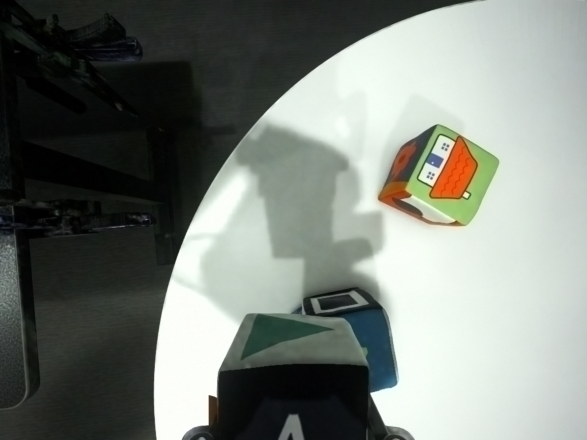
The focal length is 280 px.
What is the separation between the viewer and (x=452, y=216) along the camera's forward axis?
272mm

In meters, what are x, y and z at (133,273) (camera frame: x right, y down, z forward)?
(-0.611, 0.205, 1.058)

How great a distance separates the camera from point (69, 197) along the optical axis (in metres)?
1.051

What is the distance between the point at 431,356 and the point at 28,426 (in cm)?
148.4

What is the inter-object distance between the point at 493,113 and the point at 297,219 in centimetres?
28.7

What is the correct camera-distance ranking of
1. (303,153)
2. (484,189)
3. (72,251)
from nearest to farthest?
(484,189) → (303,153) → (72,251)

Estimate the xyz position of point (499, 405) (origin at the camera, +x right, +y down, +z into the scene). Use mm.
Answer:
(263, 238, 353)

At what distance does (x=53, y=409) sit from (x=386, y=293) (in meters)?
1.384

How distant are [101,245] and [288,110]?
3.417 ft

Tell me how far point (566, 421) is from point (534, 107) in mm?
408

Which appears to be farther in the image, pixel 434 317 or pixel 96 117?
pixel 96 117

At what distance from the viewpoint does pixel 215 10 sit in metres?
1.079

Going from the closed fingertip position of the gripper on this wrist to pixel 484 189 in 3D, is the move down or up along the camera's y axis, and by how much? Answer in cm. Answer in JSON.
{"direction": "up", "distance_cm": 13.7}

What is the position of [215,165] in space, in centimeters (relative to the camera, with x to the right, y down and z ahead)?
(-30.2, -21.0, 107.4)

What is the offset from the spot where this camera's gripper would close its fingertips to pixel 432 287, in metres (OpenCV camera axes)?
(0.174, -0.022, 0.181)

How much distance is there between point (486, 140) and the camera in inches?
13.99

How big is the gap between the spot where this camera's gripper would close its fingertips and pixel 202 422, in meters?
0.244

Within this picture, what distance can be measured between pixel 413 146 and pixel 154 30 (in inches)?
47.56

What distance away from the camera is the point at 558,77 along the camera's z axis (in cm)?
36.1

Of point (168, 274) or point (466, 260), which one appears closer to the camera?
point (466, 260)

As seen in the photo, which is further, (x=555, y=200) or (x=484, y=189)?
(x=555, y=200)

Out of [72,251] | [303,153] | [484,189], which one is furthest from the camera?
[72,251]

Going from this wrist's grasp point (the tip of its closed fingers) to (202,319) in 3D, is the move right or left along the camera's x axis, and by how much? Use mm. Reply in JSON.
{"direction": "left", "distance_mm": 114}

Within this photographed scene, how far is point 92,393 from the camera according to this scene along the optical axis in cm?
104.9

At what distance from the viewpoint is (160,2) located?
3.511 feet

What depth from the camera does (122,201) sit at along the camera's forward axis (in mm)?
1059

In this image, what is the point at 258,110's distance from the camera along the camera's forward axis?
108.2 centimetres
